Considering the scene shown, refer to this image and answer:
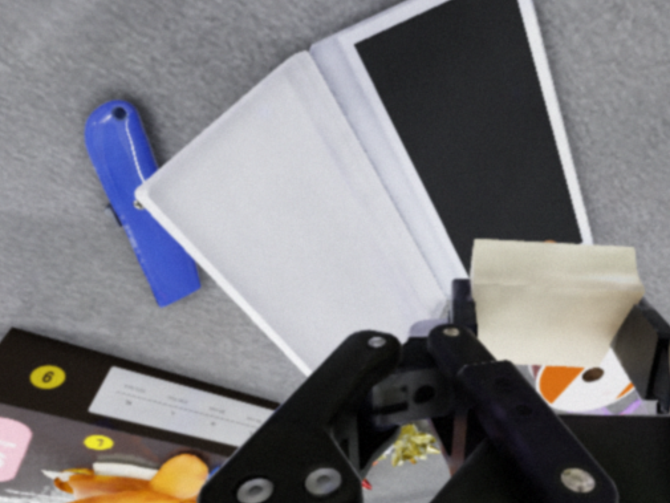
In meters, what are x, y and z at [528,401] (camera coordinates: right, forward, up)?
(0.035, 0.083, -0.028)

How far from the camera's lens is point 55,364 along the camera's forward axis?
391mm

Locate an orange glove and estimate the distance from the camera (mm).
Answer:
[177,495], 406 mm

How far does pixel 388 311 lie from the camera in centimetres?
30.8

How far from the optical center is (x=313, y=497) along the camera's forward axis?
7.5cm

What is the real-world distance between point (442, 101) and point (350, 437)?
0.21 m

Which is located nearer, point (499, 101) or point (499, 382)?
point (499, 382)

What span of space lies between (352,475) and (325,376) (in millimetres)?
29

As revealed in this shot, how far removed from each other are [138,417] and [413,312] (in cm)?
20.7

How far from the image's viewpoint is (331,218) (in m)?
0.28

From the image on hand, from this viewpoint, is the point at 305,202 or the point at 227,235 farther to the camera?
the point at 305,202

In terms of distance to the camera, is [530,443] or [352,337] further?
[352,337]

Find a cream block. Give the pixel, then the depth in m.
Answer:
(559,307), 0.138 m

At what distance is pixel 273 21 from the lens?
26.5cm

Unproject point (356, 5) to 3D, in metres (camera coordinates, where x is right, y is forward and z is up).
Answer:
(0.014, 0.256, 0.123)

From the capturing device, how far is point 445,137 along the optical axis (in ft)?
0.92

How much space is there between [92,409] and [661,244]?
1.368ft

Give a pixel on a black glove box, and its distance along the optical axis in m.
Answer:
[19,433], 0.375 m

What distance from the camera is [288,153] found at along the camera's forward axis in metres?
0.26

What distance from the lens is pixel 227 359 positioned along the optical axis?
41.0cm
